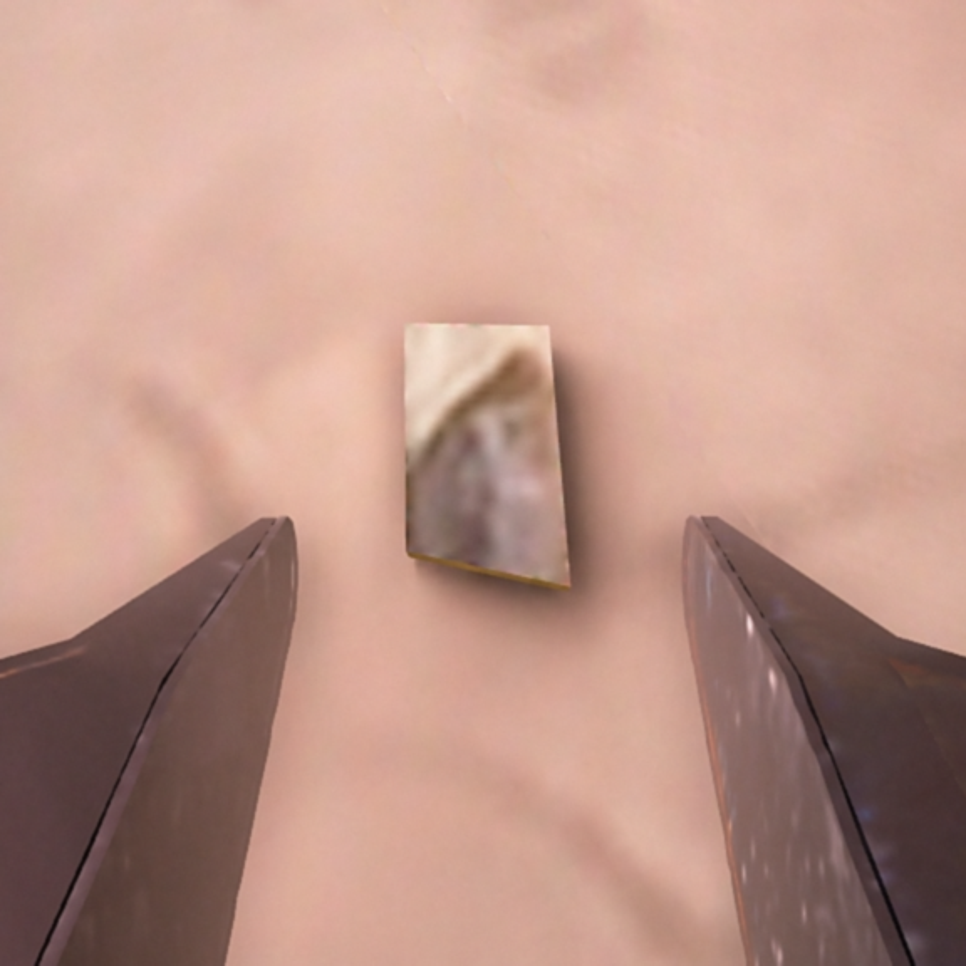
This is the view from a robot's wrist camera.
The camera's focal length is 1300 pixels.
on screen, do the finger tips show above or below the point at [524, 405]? below
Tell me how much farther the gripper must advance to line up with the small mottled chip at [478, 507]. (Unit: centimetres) 1.7 centimetres
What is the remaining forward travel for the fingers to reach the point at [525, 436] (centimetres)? 2.0 centimetres
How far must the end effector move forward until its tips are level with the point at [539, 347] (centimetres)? 2.5 centimetres
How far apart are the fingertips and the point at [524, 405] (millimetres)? 22 millimetres
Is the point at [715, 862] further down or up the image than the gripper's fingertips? down
